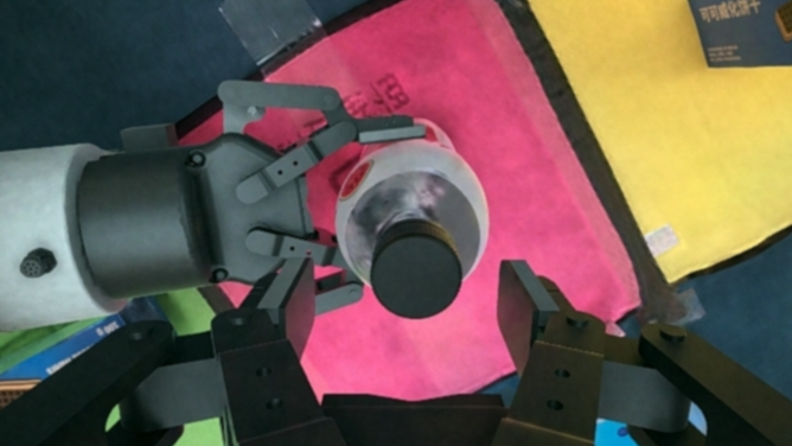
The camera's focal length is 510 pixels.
the spot at pixel column 412, row 231 depth along approach from the jaw tips (mm) = 11
the spot at pixel column 562, row 131 forward offset from the fingertips along the tool axis (mm) = 223
gripper lateral delta to the spot at pixel column 412, row 231 (mm; count right as positive) = 2
the spot at pixel column 562, row 131 vertical alignment error from the tool axis, hand camera (mm; count up as positive) = 23
the spot at pixel column 562, row 131 side-to-side offset from the fingertips (mm; count right as positive) = 116
